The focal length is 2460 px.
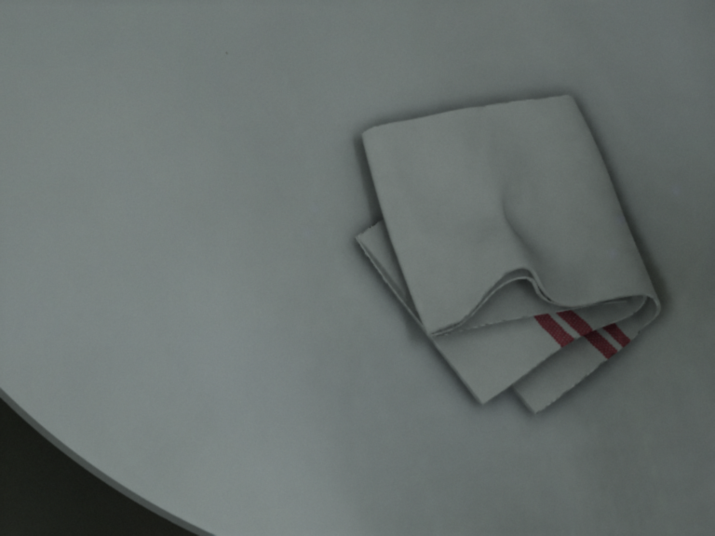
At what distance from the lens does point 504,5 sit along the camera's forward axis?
1662mm

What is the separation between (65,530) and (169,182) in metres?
0.754

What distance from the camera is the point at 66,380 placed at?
5.068 ft

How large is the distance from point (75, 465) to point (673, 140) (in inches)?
32.44

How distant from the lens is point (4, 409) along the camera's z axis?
227.9 cm

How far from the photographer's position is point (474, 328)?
1.589 metres

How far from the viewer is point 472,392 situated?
62.25 inches

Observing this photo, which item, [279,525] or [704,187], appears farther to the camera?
[704,187]

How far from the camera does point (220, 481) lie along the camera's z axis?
154.9 cm

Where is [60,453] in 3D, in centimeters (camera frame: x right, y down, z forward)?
(-27.6, 17.2, 227.9)

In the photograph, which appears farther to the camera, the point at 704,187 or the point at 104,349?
the point at 704,187

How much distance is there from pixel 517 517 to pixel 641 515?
0.275 feet

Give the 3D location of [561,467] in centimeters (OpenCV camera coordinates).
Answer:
(13.3, 13.0, 159.5)

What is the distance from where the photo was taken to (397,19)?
164.4 centimetres

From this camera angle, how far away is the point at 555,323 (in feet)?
5.246

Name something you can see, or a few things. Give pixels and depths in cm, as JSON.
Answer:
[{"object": "white towel", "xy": [517, 262], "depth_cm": 156.9}]

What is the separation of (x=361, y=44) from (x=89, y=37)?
18.1cm
